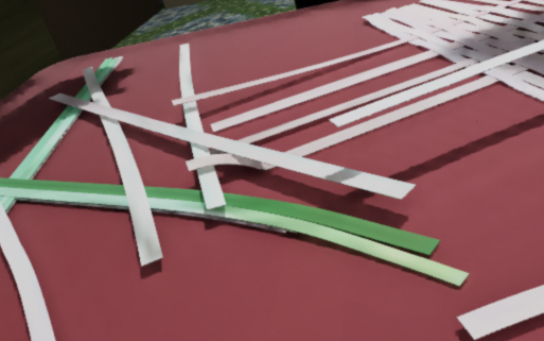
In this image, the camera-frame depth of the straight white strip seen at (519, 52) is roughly 227 mm.
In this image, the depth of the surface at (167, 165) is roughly 298 mm.
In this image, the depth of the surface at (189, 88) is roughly 377 mm.
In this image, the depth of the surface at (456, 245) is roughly 188 mm.
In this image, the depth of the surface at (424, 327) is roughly 162 mm.
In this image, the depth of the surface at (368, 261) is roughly 192 mm.
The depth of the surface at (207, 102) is 363 mm.
